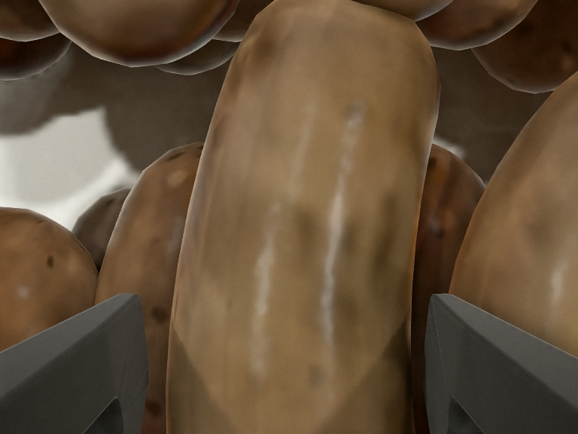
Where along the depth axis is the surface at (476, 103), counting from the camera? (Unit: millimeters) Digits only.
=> 160
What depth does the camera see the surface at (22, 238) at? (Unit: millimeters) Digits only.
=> 108
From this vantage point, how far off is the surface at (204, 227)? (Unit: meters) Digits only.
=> 0.086
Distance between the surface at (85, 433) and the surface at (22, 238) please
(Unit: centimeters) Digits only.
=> 4.1
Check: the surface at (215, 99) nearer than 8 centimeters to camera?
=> No.
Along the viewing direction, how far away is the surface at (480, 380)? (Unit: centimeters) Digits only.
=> 6.7
